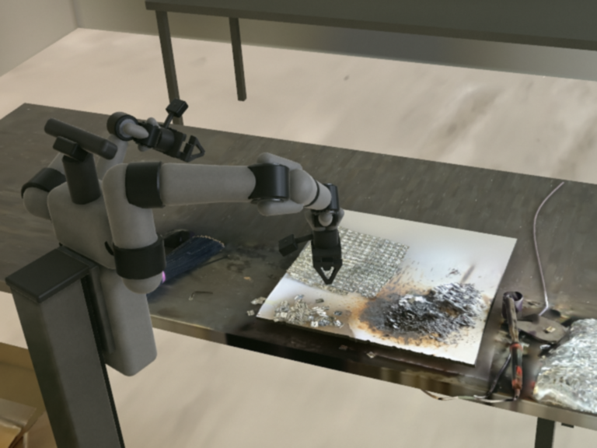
1. Quick one: depth of the spot at pixel column 88, row 314 in m?
1.84
2. Quick one: depth of the spot at pixel column 188, row 303 in m?
2.25
3. Quick one: depth of the spot at pixel column 368, row 24 in m?
3.88
4. Quick one: depth of the white stained board at column 418, row 313 in m?
2.11
5. Quick one: depth of the flat teardrop-shaped plate at column 529, row 322 in m?
2.09
